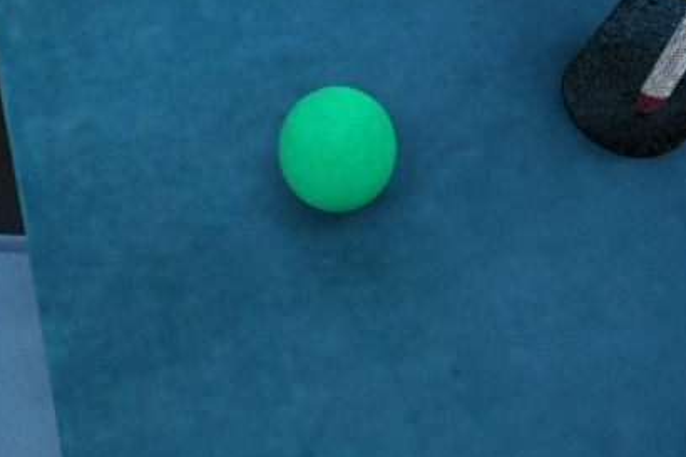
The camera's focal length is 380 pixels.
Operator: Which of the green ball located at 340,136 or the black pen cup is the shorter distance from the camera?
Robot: the green ball
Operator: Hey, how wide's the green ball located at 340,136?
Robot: 5.1 centimetres
